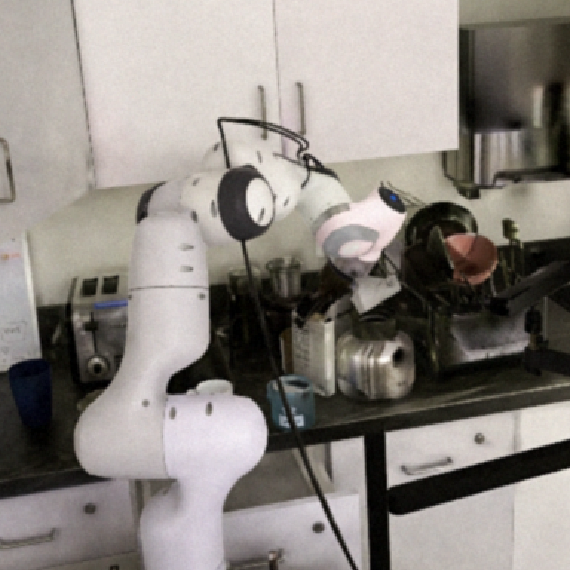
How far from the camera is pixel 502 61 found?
2.03 m

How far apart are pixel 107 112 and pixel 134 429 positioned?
815 millimetres

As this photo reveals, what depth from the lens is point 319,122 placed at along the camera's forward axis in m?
1.86

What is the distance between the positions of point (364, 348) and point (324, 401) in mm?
143

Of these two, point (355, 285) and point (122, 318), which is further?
point (122, 318)

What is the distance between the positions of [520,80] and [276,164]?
2.990 ft

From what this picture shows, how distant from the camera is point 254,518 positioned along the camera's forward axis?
1587 mm

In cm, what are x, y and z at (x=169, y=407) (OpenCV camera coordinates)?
(-15.0, 15.9, 117.3)

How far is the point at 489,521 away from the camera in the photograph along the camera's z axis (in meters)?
1.95

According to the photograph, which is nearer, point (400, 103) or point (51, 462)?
point (51, 462)

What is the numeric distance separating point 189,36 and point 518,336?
920mm

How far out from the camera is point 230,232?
1.24 metres

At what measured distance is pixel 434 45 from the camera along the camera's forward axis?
73.29 inches

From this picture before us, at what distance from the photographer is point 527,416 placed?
1.88 m

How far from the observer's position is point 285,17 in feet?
5.82

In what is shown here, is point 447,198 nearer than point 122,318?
No

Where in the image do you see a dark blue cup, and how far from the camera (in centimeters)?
(27, 385), 178.3 centimeters

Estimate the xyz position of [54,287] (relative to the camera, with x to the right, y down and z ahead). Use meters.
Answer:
(-0.562, 0.005, 2.180)

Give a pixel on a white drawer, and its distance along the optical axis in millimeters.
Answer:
[36, 536], 1715 millimeters
